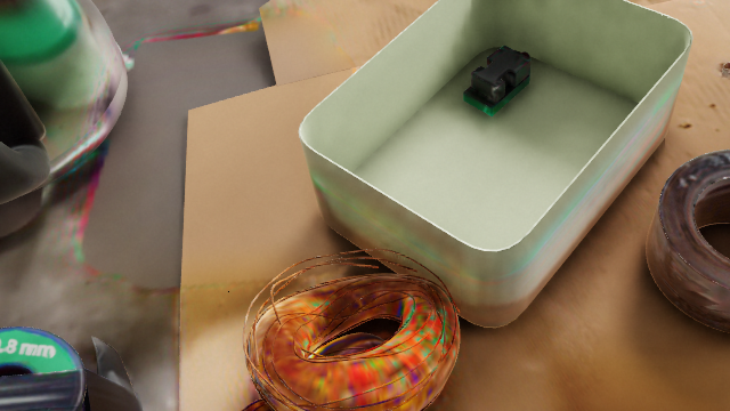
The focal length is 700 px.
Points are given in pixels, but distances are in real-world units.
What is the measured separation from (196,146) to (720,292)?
1.018ft

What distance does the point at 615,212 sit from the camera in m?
0.378

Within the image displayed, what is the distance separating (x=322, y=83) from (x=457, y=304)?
19.8 cm

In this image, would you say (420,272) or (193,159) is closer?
(420,272)

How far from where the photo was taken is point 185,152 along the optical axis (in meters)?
0.455

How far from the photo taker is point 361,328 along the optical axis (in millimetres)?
356

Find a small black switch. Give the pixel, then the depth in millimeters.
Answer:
(487, 86), 420 millimeters

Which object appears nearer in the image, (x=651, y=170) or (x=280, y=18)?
(x=651, y=170)

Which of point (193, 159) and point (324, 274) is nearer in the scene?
point (324, 274)

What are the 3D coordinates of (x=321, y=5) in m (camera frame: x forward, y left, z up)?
(0.504, 0.032, 0.144)

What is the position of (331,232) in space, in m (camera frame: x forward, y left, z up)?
(0.395, 0.019, -0.015)

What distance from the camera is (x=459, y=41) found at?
0.436 m

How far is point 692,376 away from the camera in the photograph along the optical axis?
12.56 inches

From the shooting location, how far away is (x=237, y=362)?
35.4cm

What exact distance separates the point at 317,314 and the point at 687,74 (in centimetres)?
27.7

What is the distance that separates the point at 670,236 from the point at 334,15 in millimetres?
283

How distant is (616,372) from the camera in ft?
1.066

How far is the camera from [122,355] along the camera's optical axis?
1.214 feet

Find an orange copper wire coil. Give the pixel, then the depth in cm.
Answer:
[292,319], 31.6 cm
